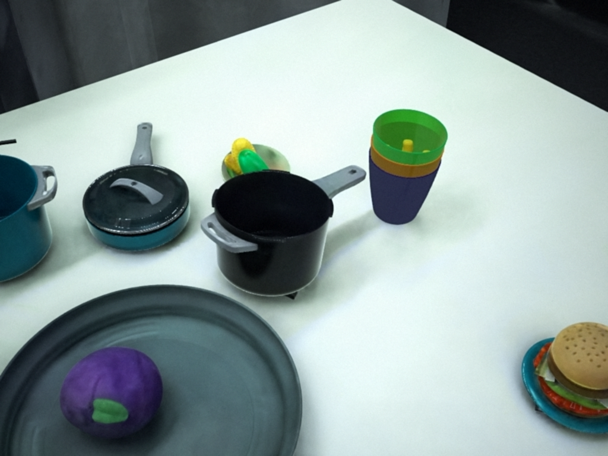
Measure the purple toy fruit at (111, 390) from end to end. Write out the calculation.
True size ≈ 7.6 cm
Opposite edges: (70, 370), (156, 413)
Size in pixels = √((156 - 70)² + (413 - 370)²) = 96 px
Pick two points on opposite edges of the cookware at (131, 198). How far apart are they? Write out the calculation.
True size ≈ 11.3 cm
Opposite edges: (83, 198), (188, 198)
Size in pixels = 188 - 83 = 105 px
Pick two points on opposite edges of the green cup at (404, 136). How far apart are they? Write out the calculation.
True size ≈ 7.9 cm
Opposite edges: (372, 136), (447, 136)
Size in pixels = 447 - 372 = 75 px
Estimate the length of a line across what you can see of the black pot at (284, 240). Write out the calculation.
True size ≈ 11.8 cm
Opposite edges: (219, 187), (325, 240)
Size in pixels = √((325 - 219)² + (240 - 187)²) = 119 px
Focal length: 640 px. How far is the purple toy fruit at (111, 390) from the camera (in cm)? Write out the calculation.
Depth = focal length · true size / size in pixels = 640 · 7.6 / 96 = 50.7 cm
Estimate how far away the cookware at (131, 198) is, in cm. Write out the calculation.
Depth = focal length · true size / size in pixels = 640 · 11.3 / 105 = 68.9 cm
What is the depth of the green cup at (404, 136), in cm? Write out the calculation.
Depth = focal length · true size / size in pixels = 640 · 7.9 / 75 = 67.4 cm
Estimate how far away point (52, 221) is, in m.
0.709
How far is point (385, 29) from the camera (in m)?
1.067
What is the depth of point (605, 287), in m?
0.671
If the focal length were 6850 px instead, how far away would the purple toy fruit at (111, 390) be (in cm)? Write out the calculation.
Depth = focal length · true size / size in pixels = 6850 · 7.6 / 96 = 542.3 cm
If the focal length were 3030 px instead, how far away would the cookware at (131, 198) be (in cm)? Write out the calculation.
Depth = focal length · true size / size in pixels = 3030 · 11.3 / 105 = 326.1 cm
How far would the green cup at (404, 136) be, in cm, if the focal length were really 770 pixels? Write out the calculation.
Depth = focal length · true size / size in pixels = 770 · 7.9 / 75 = 81.1 cm
